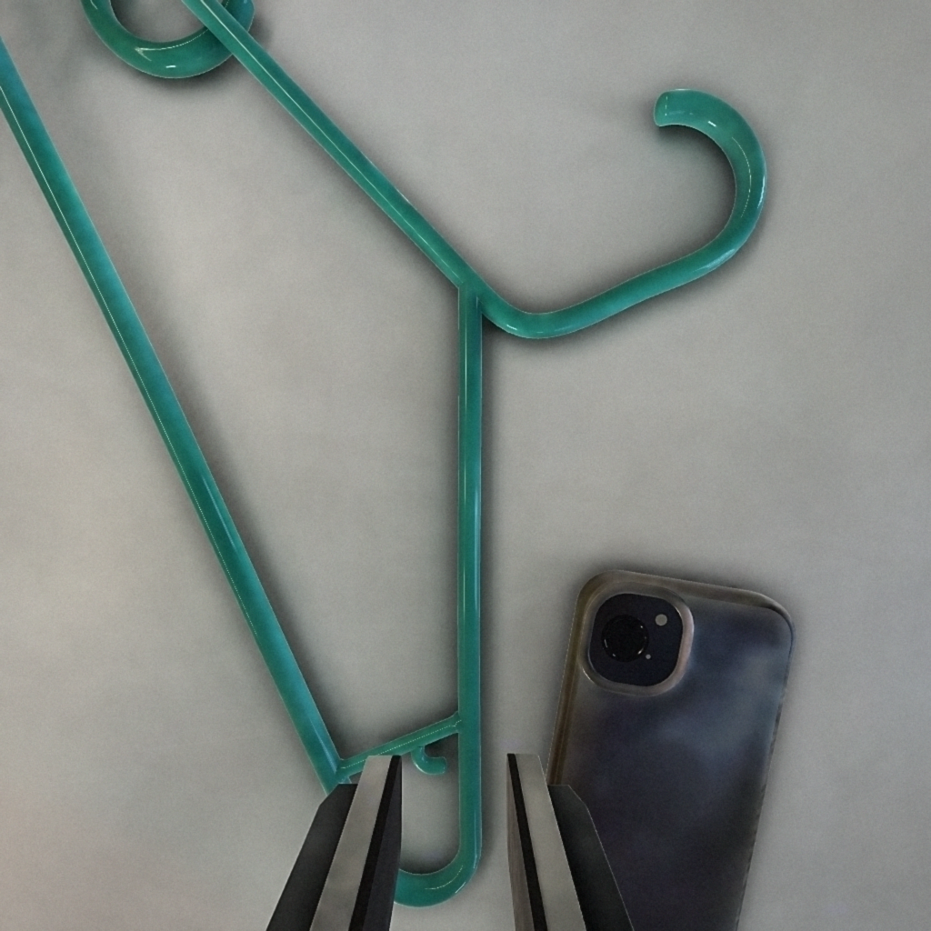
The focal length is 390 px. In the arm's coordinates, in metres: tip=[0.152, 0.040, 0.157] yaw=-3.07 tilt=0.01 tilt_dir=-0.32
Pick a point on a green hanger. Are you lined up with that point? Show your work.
Green hanger: at (26, 121)
Spot straight below the gripper: (462, 642)
Error right in the image ≈ -0.140 m
Error up in the image ≈ 0.175 m
Image right, in the arm's axes = (cos(yaw), sin(yaw)) = (cos(-3.07), sin(-3.07)) = (-0.997, -0.072)
Image up, in the arm's axes = (-sin(yaw), cos(yaw)) = (0.072, -0.997)
Move = error right · image right + error up · image up = -0.140 · (-0.997, -0.072) + 0.175 · (0.072, -0.997) = (0.152, -0.164) m
Goal = tip + move = (0.152, 0.040) + (0.152, -0.164) = (0.304, -0.124) m
Length of the move = √(0.152² + (-0.164)²) = 0.224 m
Lined up (within 0.02 m)? 0.224 ≥ 0.02, so no
